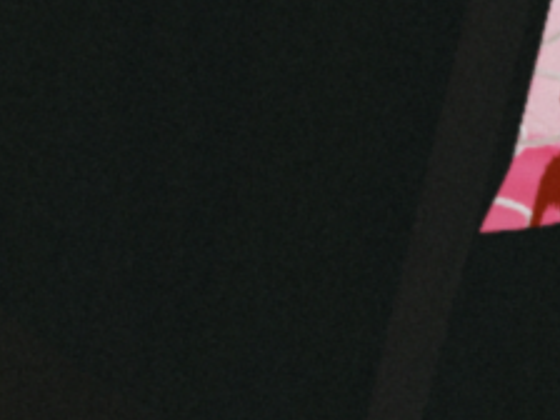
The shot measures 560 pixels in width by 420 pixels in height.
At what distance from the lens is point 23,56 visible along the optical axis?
2.8 centimetres

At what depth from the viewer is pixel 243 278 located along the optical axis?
53mm

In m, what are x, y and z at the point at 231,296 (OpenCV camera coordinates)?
(-0.004, 0.007, 0.054)

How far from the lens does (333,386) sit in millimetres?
57

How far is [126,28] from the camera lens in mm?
38

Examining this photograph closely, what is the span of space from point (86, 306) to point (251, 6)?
0.02m

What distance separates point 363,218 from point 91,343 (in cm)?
2.1

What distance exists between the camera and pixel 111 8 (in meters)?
0.04

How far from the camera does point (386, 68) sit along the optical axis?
4.1 cm

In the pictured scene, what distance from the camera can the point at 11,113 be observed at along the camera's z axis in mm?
28

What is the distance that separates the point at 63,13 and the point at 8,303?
0.050 feet

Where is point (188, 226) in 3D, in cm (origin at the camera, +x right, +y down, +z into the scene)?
(-0.7, 0.1, 5.0)

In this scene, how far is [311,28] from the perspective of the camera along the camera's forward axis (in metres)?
0.04

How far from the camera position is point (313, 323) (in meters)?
0.05

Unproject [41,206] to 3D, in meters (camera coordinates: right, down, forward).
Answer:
(-0.013, 0.000, 0.033)
